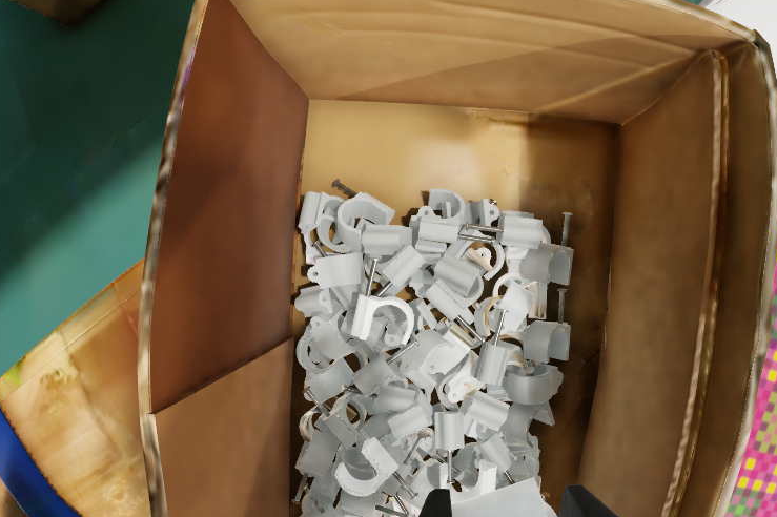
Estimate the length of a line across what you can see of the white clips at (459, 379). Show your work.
Physical span ≈ 11.2 cm
Edges: (306, 373), (561, 384)
Apparent span = √((561 − 306)² + (384 − 373)²) = 255 px
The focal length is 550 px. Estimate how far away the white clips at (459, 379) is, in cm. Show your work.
Depth = focal length × physical span / apparent span = 550 × 11.2 / 255 = 24.2 cm
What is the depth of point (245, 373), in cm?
17.7
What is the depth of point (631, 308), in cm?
19.8
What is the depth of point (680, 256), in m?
0.146
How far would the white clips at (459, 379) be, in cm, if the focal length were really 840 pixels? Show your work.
Depth = focal length × physical span / apparent span = 840 × 11.2 / 255 = 36.9 cm
